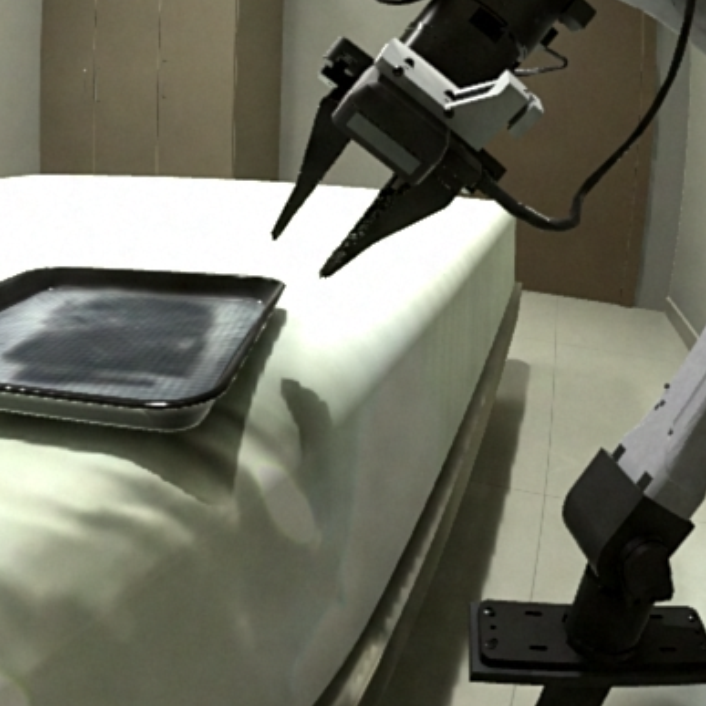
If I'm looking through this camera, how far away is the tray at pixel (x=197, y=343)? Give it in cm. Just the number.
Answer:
35.5
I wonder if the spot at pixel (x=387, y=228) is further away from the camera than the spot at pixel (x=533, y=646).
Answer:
no
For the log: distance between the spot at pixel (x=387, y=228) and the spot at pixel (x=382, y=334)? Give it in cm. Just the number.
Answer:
16.8
